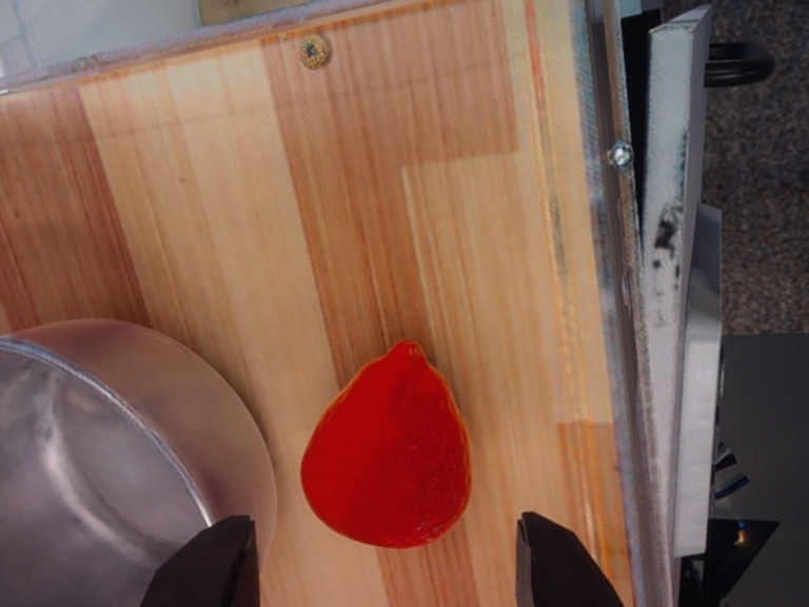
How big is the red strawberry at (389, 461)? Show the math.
True size ≈ 4.1 cm
Edge pixels: (317, 517), (458, 409)
Apparent size = √((458 - 317)² + (517 - 409)²) = 178 px
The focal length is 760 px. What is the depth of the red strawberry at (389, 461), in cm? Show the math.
Depth = focal length × true size / apparent size = 760 × 4.1 / 178 = 17.5 cm
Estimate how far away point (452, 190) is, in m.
0.180
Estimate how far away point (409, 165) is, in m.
0.182
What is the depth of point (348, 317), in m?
0.203
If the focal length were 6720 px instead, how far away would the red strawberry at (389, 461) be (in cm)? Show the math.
Depth = focal length × true size / apparent size = 6720 × 4.1 / 178 = 154.8 cm
